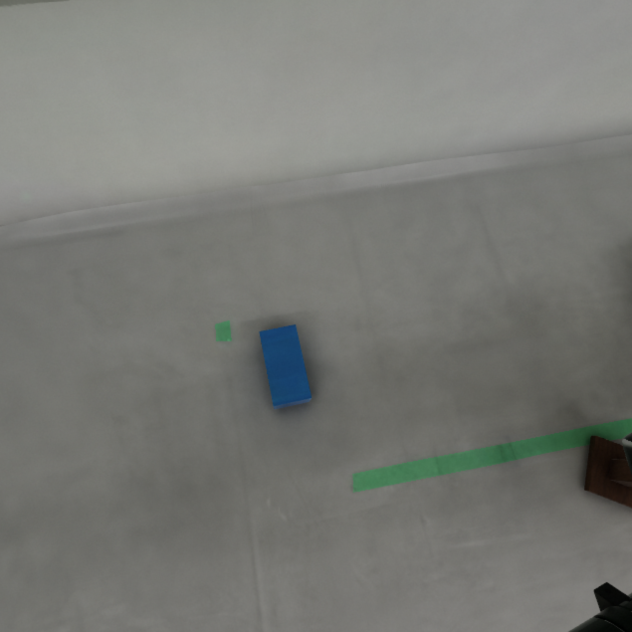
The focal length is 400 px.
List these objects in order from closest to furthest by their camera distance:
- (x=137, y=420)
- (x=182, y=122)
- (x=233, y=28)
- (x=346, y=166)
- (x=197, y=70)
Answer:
(x=233, y=28) → (x=197, y=70) → (x=182, y=122) → (x=137, y=420) → (x=346, y=166)

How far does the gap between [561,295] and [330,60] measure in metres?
0.391

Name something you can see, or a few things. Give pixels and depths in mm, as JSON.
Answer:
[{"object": "blue block", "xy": [293, 368], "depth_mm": 414}]

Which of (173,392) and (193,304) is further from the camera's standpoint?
(193,304)

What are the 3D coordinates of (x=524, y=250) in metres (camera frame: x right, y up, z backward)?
(0.270, 0.086, -0.527)

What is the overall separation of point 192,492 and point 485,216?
0.492 m

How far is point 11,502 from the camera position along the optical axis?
1.275 ft

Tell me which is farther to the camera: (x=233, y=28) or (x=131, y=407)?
(x=131, y=407)

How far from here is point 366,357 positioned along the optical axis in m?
0.465

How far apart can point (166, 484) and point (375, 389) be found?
24.5 cm

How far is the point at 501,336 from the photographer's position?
1.599 feet

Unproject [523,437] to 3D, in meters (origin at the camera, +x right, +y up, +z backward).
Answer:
(0.230, -0.135, -0.453)

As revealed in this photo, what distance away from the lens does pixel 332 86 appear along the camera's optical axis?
0.388 metres

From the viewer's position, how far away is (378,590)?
0.395 meters

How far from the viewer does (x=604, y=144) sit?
0.584 m

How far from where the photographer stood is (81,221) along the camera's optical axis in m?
0.478

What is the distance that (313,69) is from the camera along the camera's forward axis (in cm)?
36.5

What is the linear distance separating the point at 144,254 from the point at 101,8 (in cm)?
25.8
